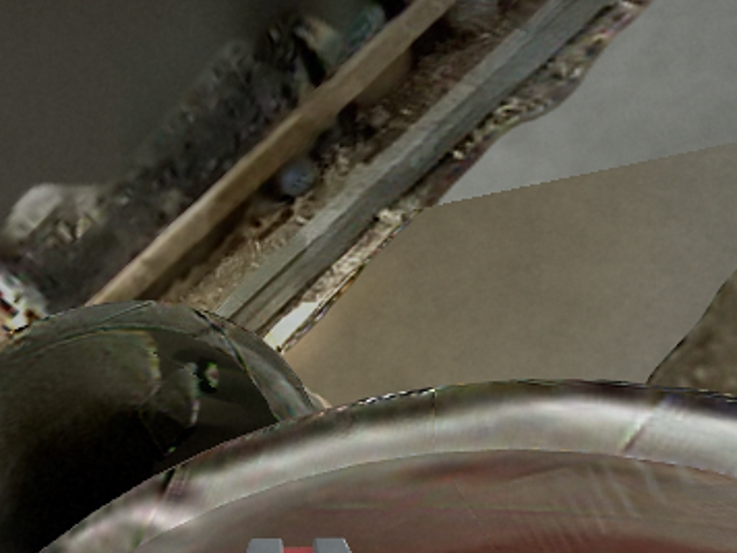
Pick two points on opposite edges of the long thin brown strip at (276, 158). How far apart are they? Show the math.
Physical size ~ 9.4 cm
Edge pixels: (259, 140), (295, 179)
Apparent size = sqrt((295 - 259)**2 + (179 - 140)**2) = 53 px
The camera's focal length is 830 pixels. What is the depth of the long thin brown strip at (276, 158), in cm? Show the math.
Depth = focal length * physical size / apparent size = 830 * 9.4 / 53 = 147.2 cm
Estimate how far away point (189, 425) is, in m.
0.91
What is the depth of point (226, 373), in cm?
78.8
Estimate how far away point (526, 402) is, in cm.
13.6
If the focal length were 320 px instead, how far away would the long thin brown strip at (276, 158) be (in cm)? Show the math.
Depth = focal length * physical size / apparent size = 320 * 9.4 / 53 = 56.8 cm
